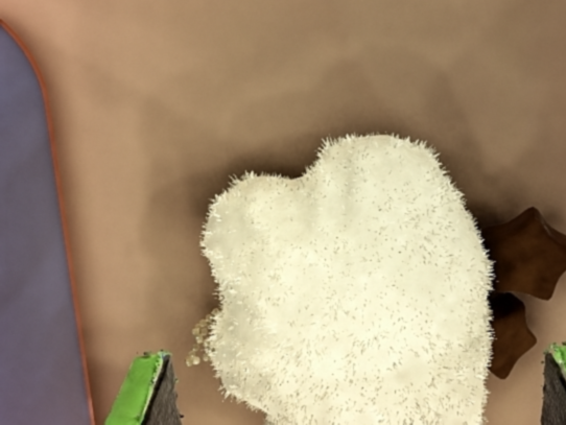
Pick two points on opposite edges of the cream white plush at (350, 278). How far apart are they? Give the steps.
Real size ≈ 8.3 cm
Edges: (215, 278), (559, 278)
Size in the image = 559 − 215 = 344 px
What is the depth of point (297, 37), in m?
0.158
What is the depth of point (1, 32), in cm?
15.6
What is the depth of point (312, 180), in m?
0.148
